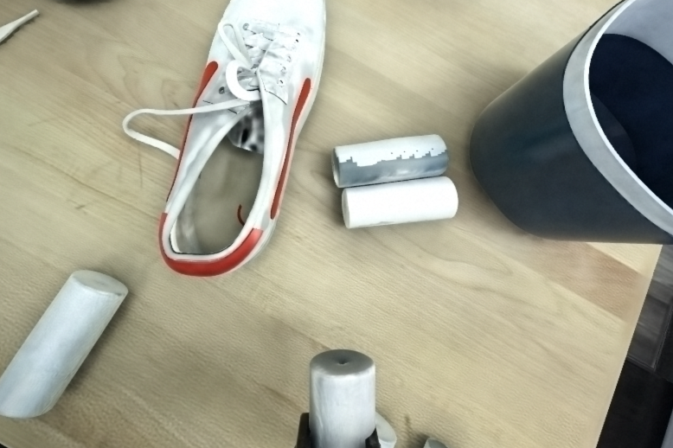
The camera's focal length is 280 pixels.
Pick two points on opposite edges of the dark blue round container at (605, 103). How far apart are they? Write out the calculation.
Real size ≈ 12.9 cm
Opposite edges: (622, 0), (622, 243)
Apparent size = 243 − 0 = 243 px
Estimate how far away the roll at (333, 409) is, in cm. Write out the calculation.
Real size ≈ 3.2 cm
Opposite edges: (308, 409), (375, 409)
Apparent size = 375 − 308 = 67 px
Depth = focal length × real size / apparent size = 280 × 3.2 / 67 = 13.4 cm
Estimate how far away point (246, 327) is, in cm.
20.6
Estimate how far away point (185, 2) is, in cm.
23.9
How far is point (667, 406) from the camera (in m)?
1.080
